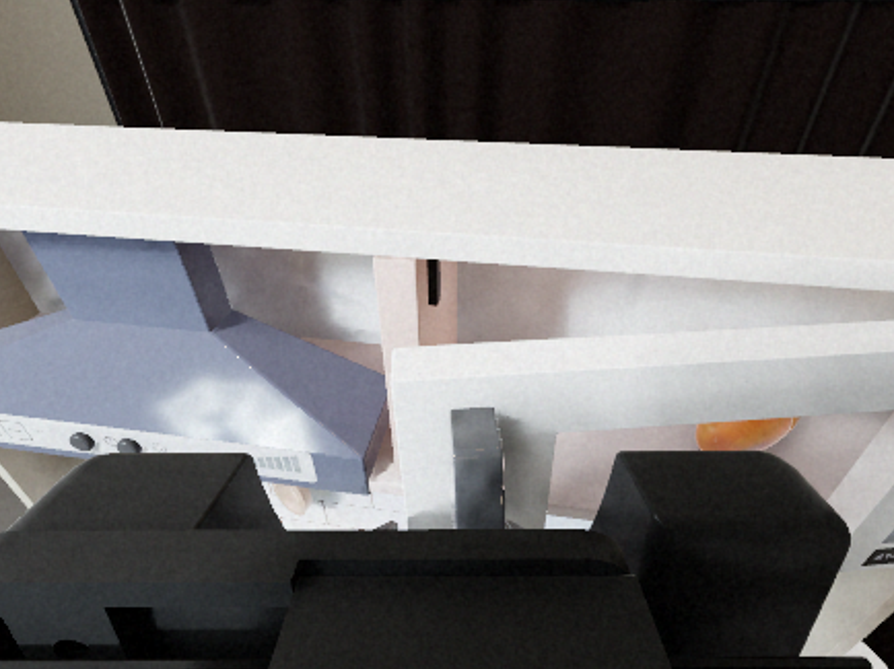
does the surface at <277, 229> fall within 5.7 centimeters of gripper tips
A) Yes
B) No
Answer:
B
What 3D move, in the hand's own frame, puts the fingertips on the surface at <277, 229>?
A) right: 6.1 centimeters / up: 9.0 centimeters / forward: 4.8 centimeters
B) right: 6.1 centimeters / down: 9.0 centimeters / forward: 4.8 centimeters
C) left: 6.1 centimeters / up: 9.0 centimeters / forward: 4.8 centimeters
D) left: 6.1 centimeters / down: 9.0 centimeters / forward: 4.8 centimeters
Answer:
C
